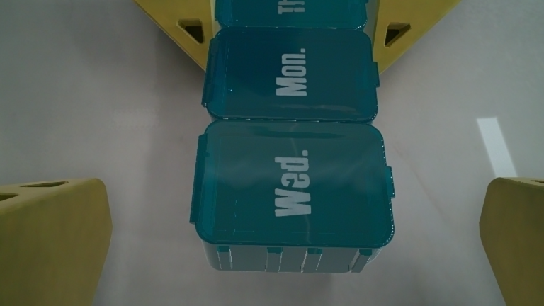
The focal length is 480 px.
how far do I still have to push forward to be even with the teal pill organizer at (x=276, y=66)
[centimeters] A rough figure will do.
Approx. 2 centimeters.
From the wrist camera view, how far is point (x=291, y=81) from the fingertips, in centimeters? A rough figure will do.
Close to 3 centimeters.
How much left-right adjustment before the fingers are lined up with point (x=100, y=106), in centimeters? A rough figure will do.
About 6 centimeters to the left.
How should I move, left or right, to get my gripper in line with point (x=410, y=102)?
Right, judging by the image.
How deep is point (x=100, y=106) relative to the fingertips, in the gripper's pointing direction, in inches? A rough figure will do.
Something like 2 inches.
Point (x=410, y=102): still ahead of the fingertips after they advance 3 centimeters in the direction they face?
Yes
